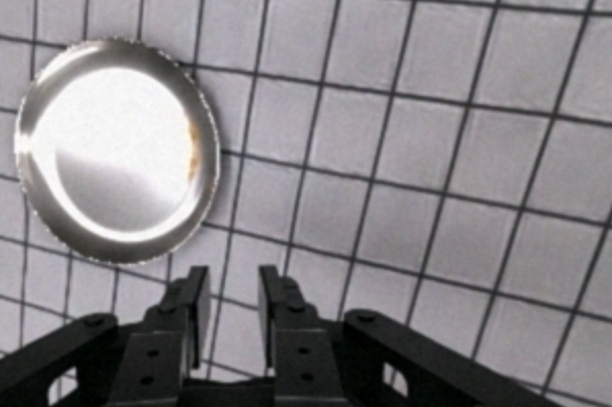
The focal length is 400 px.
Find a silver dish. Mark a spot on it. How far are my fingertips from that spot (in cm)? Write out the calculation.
Where the fingertips would meet: at (233, 297), depth ≈ 15.2 cm
Silver dish: at (89, 148), depth ≈ 26.3 cm
Ahead = object depth - fingertip depth = 26.3 - 15.2 = 11.1 cm
Right of the fingertips ≈ -10.0 cm
Down from the fingertips ≈ -7.0 cm
Straight-line distance = √(ahead² + right² + down²) = √(11.1² + (-10.0)² + (-7.0)²) = 16.5 cm
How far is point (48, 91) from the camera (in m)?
0.259
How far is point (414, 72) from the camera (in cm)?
20.9
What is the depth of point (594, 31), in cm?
18.5
